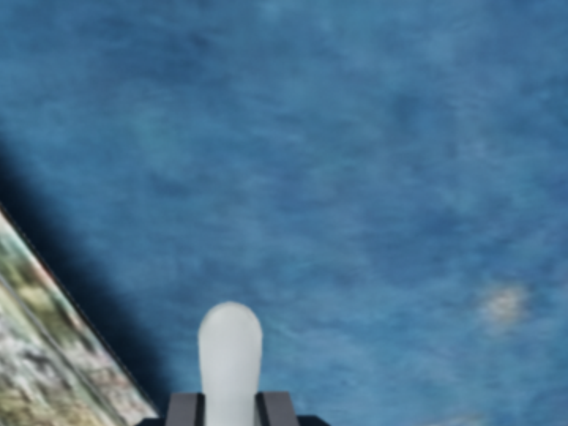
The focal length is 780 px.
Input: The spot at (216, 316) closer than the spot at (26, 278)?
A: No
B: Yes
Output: B
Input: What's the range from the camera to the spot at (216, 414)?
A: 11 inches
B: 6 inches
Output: B
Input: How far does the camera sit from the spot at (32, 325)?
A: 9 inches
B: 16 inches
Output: A
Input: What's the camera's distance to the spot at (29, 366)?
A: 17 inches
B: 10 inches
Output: B
